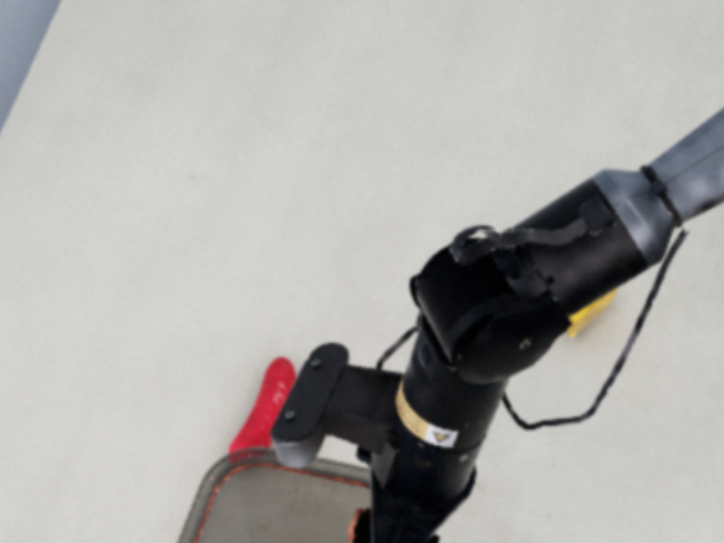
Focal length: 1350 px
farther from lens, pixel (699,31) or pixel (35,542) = pixel (699,31)
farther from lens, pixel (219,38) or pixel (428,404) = pixel (219,38)
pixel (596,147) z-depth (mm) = 1153
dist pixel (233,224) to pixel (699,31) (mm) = 439
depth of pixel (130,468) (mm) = 1042
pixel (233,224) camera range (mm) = 1134
